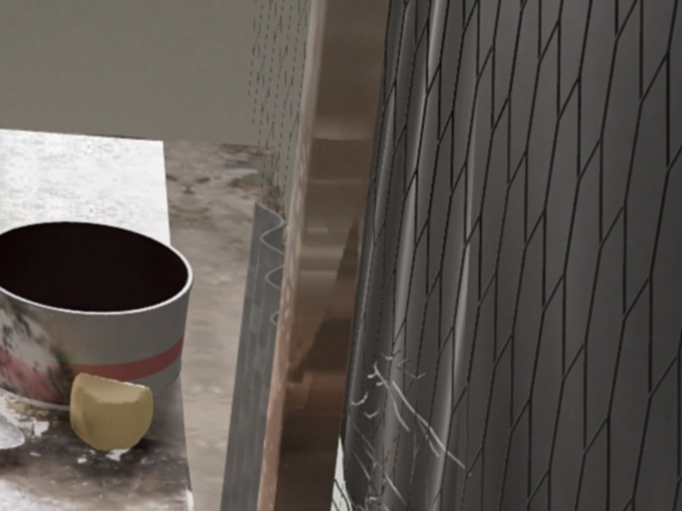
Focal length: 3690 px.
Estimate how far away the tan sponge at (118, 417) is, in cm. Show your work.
Real size ≈ 6.1 cm
Edge pixels: (70, 406), (149, 424)
Size in pixels = sqrt((149 - 70)^2 + (424 - 406)^2) = 81 px
Depth = focal length * real size / size in pixels = 3690 * 6.1 / 81 = 277.9 cm
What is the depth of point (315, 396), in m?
2.16
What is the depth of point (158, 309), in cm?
280.8
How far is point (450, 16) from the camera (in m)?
4.04
